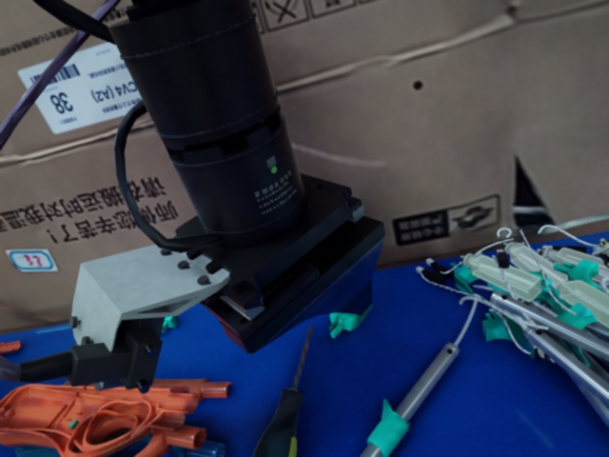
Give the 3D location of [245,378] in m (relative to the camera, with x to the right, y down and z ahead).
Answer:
(-0.042, 0.107, 0.285)

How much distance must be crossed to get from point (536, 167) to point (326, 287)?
0.225 meters

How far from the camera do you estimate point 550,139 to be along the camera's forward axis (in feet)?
1.007

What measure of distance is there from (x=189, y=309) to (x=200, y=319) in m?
0.022

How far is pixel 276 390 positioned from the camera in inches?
10.56

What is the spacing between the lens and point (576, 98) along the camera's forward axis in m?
0.292

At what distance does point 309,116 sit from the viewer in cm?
29.1

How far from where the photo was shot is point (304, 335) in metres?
0.306

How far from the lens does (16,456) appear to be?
279 mm

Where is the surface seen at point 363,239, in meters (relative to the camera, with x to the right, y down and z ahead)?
(0.032, 0.006, 0.214)

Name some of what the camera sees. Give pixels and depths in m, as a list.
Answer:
- metallic tube [384,433]: 0.211 m

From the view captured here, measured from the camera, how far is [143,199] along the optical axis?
1.115 ft

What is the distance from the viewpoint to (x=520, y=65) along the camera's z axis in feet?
0.913

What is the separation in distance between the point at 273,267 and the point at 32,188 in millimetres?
272

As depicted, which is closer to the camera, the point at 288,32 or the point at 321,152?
the point at 288,32

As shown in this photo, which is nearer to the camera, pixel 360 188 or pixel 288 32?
pixel 288 32

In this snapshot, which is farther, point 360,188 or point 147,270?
point 360,188

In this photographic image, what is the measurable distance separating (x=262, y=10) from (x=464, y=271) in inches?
9.21
